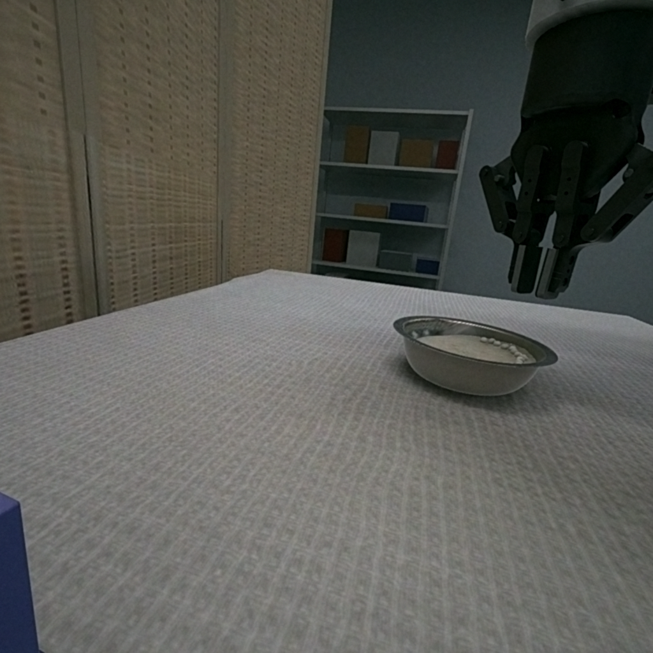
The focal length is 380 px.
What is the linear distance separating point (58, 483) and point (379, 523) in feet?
0.459

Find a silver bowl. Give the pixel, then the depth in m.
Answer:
(422, 354), 0.303 m

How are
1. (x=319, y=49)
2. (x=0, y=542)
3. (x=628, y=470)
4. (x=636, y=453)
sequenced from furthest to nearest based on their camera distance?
(x=319, y=49), (x=636, y=453), (x=628, y=470), (x=0, y=542)

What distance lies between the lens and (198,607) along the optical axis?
119mm

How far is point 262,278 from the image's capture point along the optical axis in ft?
2.570

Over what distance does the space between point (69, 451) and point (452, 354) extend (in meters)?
0.238

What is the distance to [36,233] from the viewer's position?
0.450m

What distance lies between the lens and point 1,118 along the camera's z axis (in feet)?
1.288

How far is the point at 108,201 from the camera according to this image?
1.848 feet

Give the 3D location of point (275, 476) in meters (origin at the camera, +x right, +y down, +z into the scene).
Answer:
(-0.025, 0.073, 0.184)

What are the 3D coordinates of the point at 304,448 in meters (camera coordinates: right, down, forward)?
(-0.012, 0.067, 0.209)

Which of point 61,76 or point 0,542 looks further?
point 61,76

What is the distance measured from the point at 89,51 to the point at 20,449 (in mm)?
537

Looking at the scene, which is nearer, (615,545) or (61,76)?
(615,545)

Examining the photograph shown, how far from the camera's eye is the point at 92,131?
0.509 m

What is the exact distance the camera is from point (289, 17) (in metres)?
1.035

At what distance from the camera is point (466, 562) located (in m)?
0.146

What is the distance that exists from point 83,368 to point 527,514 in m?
0.298
